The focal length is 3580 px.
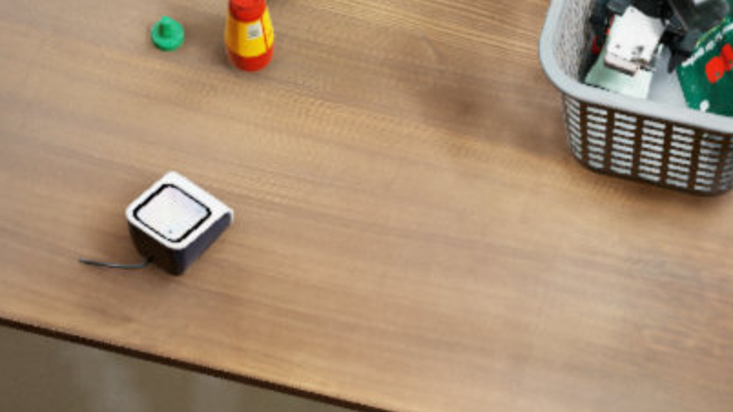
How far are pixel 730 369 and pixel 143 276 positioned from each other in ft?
2.357

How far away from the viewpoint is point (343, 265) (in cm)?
435.8

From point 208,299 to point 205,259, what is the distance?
54mm

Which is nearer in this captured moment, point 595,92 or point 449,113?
point 595,92

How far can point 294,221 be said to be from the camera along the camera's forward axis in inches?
172.67

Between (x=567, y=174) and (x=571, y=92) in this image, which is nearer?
(x=571, y=92)

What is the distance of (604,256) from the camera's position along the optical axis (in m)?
4.360

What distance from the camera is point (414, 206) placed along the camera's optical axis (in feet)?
14.414

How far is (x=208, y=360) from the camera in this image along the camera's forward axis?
430.1cm

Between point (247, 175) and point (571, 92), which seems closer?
point (571, 92)

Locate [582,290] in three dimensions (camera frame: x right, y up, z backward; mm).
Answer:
(262, -103, -4339)

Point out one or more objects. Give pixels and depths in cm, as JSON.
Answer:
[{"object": "white barcode scanner", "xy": [175, 241], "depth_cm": 427.5}]

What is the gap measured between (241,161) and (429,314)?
0.312m

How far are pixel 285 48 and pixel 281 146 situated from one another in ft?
0.460

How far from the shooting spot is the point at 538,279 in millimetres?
4346

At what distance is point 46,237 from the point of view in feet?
14.366

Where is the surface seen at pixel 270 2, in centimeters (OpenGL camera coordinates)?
(-12.1, 25.7, -452.8)

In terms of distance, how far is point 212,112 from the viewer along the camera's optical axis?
4.457 meters
